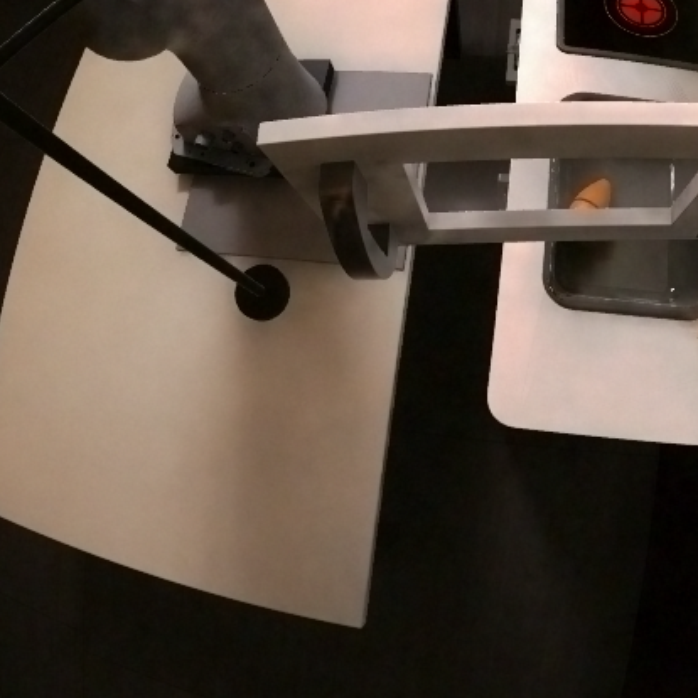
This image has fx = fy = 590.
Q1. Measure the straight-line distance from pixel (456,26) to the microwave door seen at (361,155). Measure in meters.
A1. 1.074

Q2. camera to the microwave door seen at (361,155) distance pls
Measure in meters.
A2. 0.199

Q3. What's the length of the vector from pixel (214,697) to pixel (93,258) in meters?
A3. 0.921

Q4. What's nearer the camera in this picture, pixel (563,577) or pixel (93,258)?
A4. pixel (93,258)

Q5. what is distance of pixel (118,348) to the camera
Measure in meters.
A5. 0.774

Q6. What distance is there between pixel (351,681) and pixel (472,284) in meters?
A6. 0.824

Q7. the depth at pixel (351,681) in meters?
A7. 1.050

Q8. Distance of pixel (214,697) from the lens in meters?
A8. 1.106

